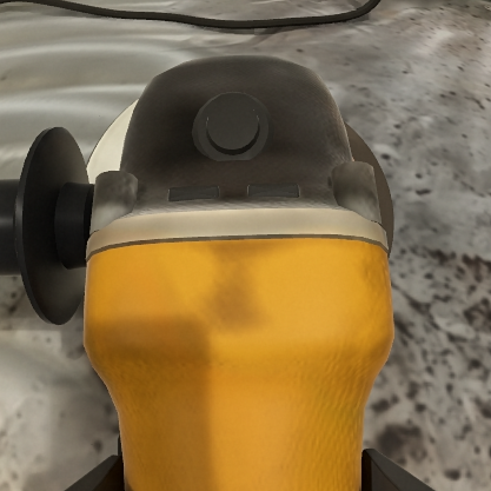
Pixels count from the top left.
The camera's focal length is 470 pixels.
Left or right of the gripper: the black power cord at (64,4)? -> left
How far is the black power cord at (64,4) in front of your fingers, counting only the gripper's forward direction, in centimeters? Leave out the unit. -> 31.0
